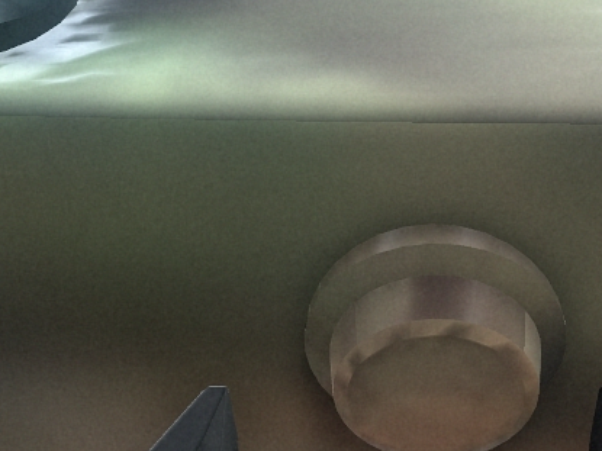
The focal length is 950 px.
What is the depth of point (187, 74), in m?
0.13
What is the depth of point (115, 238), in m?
0.14
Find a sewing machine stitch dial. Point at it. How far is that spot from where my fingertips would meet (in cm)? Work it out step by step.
Where the fingertips would meet: at (414, 413), depth ≈ 14.4 cm
Sewing machine stitch dial: at (427, 331), depth ≈ 12.8 cm
Forward = object depth - fingertip depth = 12.8 - 14.4 = -1.6 cm
Right of the fingertips ≈ 0.2 cm
Down from the fingertips ≈ -1.2 cm
Straight-line distance = √(forward² + right² + down²) = √((-1.6)² + 0.2² + (-1.2)²) = 2.0 cm
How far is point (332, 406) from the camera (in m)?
0.15
